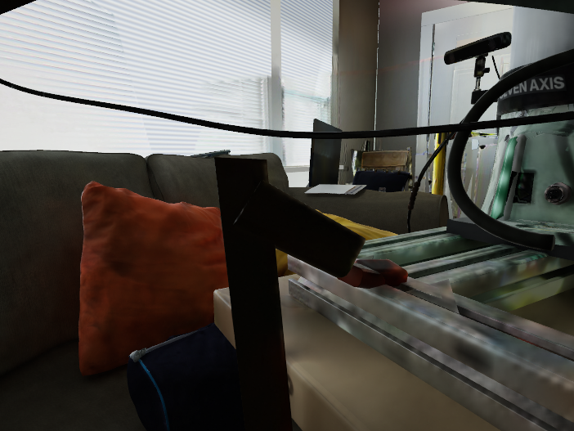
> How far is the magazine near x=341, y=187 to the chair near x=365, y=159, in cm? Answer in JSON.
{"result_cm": 131.2}
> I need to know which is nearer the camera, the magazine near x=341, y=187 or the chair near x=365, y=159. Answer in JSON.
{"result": "magazine"}
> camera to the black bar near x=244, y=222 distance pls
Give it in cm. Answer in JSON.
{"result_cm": 16.9}
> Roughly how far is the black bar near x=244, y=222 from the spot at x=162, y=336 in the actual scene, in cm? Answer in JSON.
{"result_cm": 67.6}
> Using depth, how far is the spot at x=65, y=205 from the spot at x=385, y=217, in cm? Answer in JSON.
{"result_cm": 100.1}
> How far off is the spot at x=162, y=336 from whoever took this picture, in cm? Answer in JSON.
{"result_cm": 75.1}
